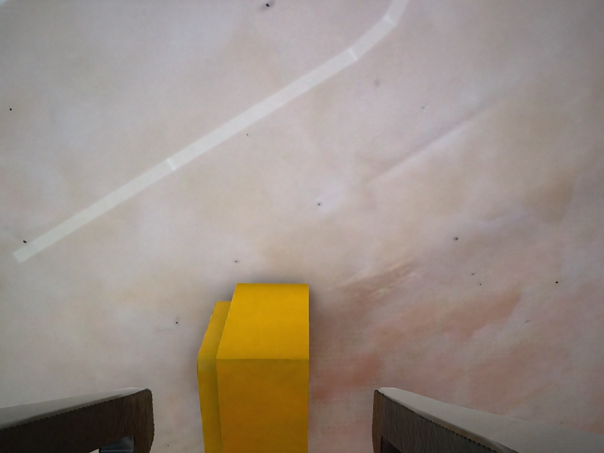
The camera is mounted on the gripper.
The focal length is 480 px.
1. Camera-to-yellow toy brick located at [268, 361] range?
98 millimetres
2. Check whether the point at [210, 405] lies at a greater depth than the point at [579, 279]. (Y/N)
N
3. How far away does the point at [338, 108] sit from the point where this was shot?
110 millimetres
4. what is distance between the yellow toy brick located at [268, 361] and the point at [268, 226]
36 millimetres
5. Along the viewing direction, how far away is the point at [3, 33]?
105 millimetres
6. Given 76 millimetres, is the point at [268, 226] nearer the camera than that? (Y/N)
N
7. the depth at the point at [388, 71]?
107 millimetres
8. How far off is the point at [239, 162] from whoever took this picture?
115 millimetres
